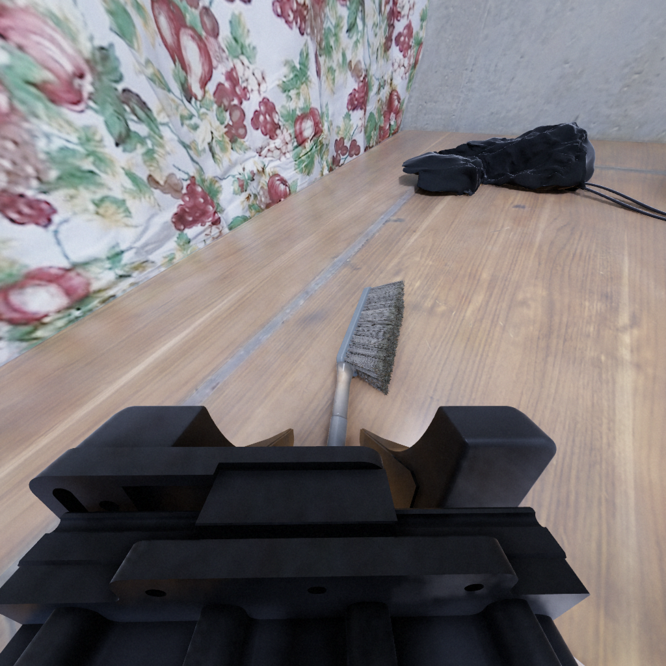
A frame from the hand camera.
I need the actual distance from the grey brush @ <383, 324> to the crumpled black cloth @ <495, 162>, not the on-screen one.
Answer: 54.6 cm.
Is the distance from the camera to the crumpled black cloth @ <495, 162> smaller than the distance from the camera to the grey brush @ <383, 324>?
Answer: No.
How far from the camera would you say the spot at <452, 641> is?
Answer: 3.0 cm.
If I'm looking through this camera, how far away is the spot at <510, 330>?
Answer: 25.4 cm.
